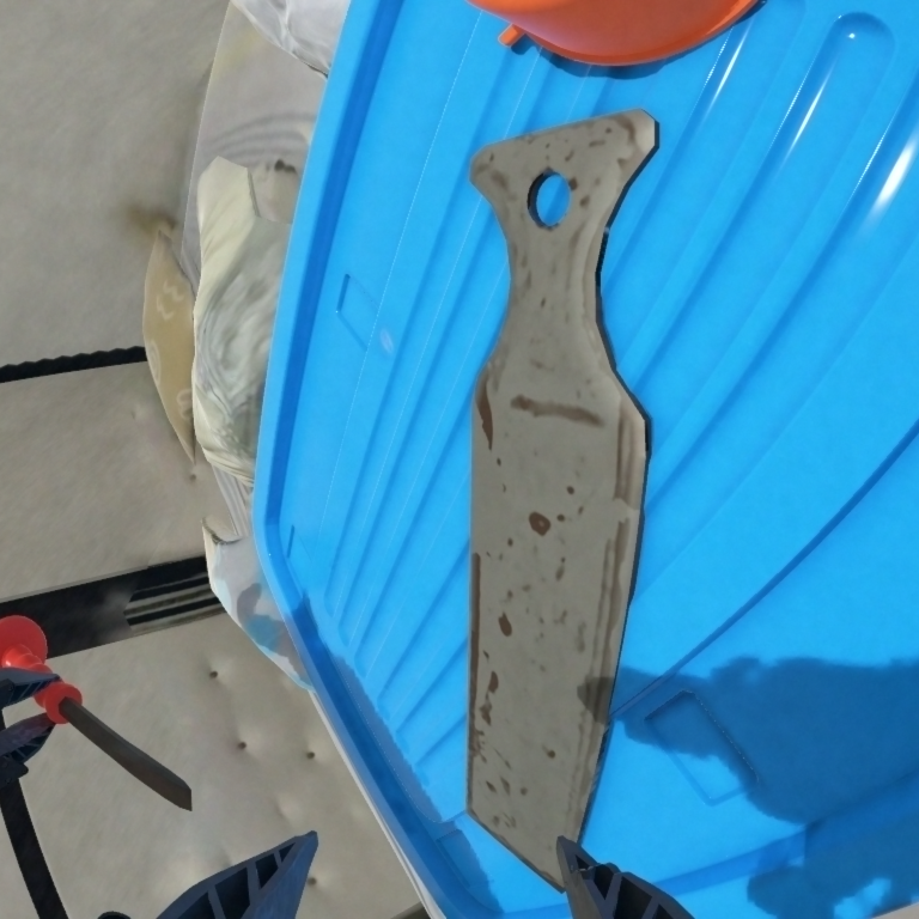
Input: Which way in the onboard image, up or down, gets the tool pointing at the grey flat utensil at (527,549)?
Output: up
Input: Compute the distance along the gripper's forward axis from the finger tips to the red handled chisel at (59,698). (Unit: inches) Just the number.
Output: 7.9
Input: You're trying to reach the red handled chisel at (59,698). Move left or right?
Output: left
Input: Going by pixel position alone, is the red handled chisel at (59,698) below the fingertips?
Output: no
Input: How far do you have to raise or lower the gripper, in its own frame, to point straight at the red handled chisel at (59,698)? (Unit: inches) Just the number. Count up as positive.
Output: -3.1
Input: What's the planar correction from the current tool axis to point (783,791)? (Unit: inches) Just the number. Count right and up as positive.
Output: (5.0, -1.0)
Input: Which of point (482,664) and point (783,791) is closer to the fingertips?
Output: point (783,791)
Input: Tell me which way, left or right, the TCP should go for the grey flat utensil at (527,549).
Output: right
